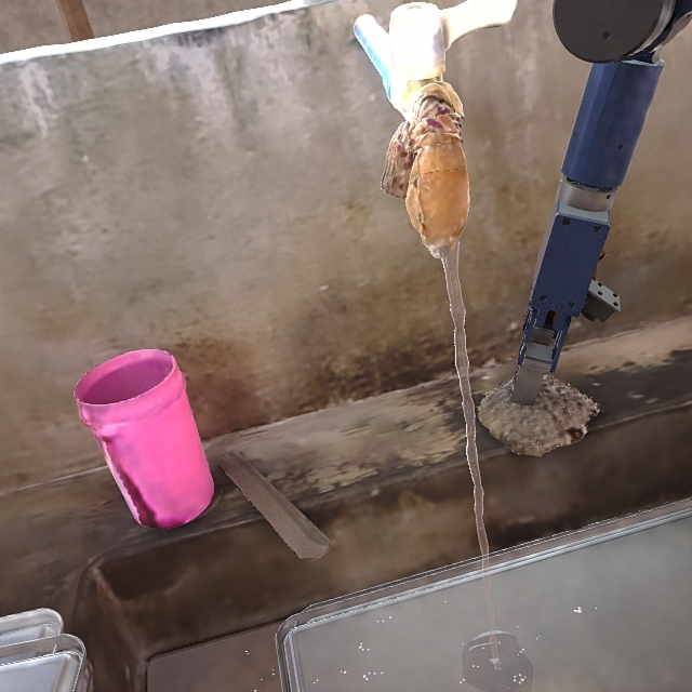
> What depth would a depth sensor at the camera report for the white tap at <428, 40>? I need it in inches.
14.0 inches
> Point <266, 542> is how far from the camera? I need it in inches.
24.6 inches
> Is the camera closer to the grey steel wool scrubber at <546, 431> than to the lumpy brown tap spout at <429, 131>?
No
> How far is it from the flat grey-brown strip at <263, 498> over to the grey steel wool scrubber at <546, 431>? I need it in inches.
10.4 inches
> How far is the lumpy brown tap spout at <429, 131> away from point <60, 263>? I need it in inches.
15.6 inches
